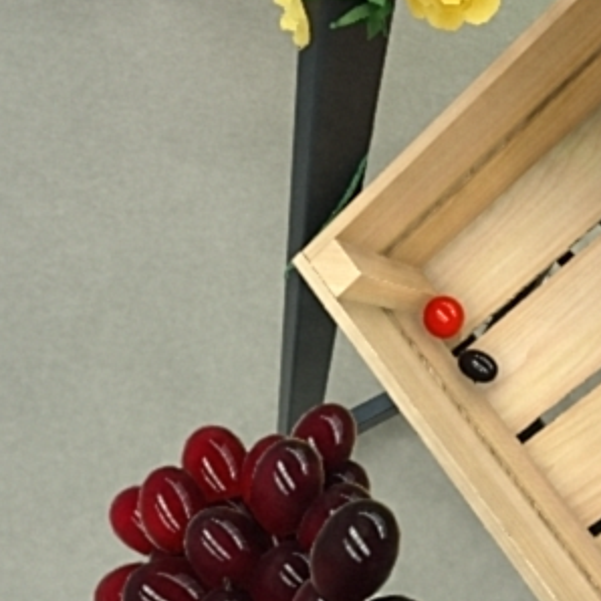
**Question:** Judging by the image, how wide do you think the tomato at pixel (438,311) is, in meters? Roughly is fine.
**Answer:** about 0.03m

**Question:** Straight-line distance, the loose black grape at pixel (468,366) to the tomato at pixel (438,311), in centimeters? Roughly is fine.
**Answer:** about 4cm

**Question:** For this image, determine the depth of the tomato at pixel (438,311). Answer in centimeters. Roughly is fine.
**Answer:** about 47cm

